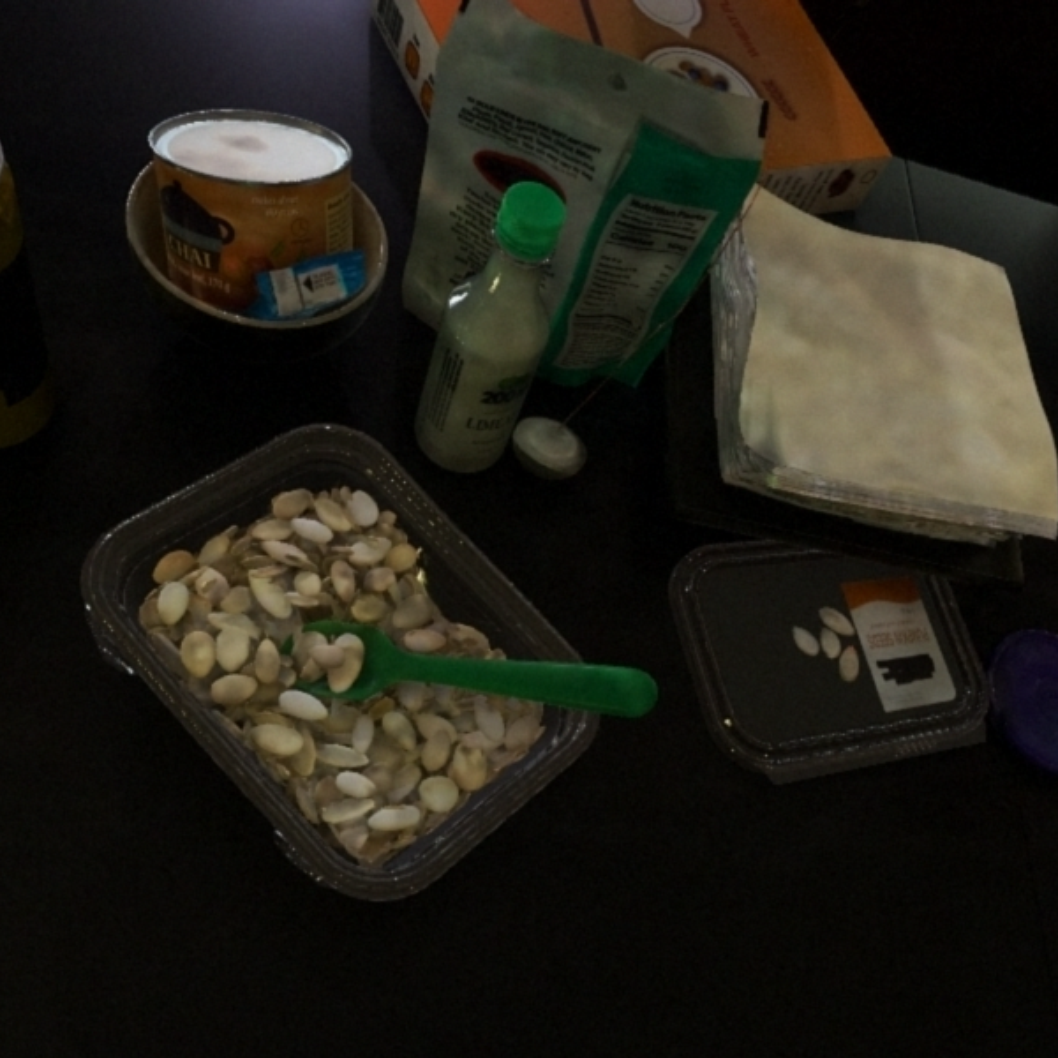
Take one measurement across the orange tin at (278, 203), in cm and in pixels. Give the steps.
Physical size ~ 8.3 cm
Opposite edges: (162, 221), (350, 192)
Size in pixels = sqrt((350 - 162)**2 + (221 - 192)**2) = 190 px
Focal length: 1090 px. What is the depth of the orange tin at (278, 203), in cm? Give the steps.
Distance = focal length * physical size / size in pixels = 1090 * 8.3 / 190 = 47.6 cm
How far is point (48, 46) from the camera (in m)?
0.590
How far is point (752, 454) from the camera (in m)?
0.541
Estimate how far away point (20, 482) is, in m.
0.484
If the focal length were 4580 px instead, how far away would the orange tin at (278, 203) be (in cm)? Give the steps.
Distance = focal length * physical size / size in pixels = 4580 * 8.3 / 190 = 200.1 cm
